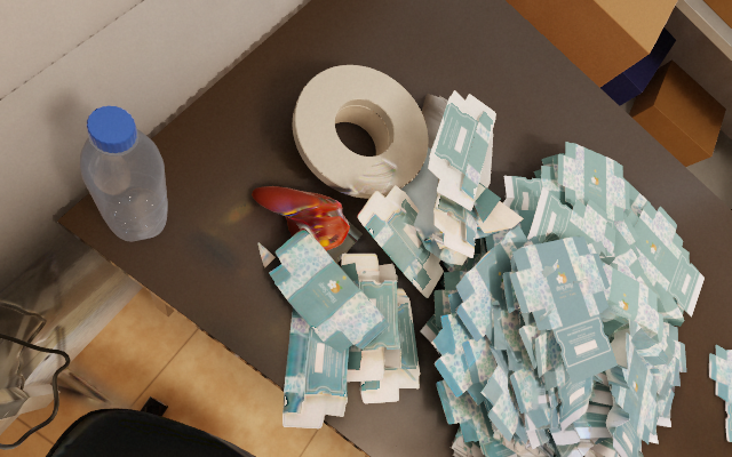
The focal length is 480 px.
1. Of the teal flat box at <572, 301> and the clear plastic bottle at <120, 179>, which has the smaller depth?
The clear plastic bottle.
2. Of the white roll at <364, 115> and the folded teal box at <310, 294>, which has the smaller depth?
The folded teal box.
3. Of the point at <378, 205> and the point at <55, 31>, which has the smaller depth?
The point at <55, 31>.
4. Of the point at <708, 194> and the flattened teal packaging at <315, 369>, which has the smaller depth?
The flattened teal packaging at <315, 369>.
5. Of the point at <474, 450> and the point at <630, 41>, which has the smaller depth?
The point at <474, 450>.
